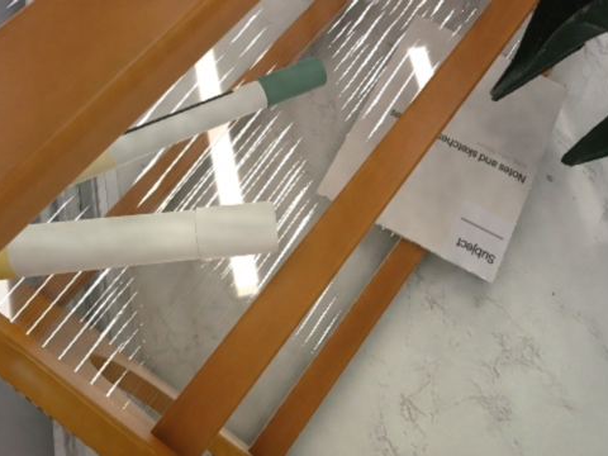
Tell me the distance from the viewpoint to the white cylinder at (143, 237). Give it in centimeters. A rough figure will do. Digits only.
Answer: 19
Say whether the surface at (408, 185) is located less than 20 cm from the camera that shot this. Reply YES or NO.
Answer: NO
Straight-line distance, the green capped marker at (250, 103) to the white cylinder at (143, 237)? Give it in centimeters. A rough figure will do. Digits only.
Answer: 7
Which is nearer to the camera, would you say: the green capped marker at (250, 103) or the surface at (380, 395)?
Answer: green capped marker at (250, 103)
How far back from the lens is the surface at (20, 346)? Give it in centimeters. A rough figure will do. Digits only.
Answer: 17
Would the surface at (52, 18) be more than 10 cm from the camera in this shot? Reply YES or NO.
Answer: NO
